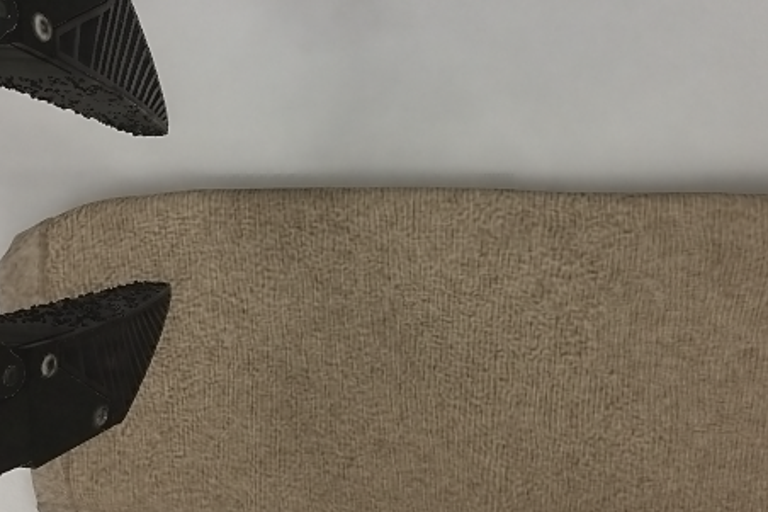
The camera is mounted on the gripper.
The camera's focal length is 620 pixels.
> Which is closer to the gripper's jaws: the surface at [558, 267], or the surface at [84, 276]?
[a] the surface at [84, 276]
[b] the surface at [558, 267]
[a]
